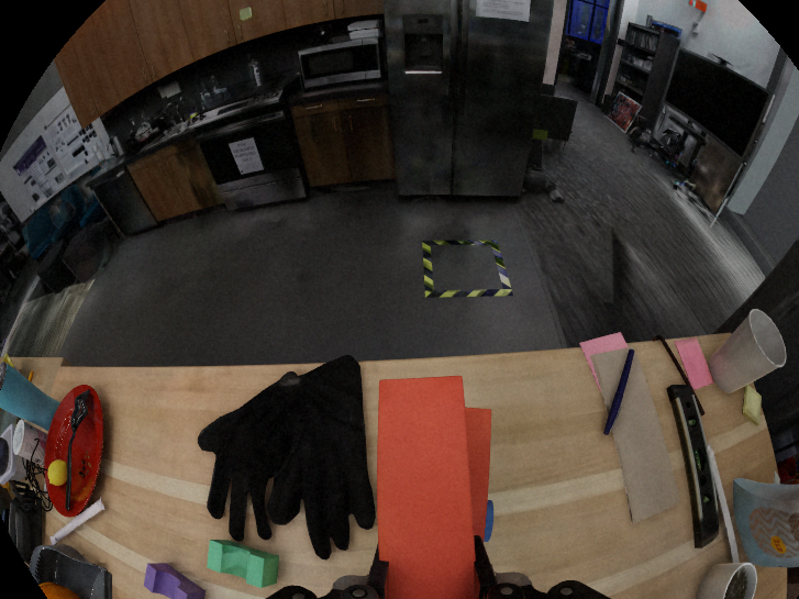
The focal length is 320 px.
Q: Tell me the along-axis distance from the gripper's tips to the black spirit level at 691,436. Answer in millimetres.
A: 188 mm
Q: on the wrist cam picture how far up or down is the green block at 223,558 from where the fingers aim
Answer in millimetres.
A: 137 mm down
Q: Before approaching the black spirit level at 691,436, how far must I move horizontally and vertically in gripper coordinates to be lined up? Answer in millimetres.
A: 362 mm right / 25 mm down
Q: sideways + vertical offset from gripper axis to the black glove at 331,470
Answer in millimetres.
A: 103 mm left / 35 mm down
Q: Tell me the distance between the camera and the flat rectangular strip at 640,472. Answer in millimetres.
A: 303 mm
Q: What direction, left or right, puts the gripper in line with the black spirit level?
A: right
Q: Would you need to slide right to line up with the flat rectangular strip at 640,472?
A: yes
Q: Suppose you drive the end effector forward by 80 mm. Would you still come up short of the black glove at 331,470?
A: yes
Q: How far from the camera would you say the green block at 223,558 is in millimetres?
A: 235 mm
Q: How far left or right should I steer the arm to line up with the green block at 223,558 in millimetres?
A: 221 mm left
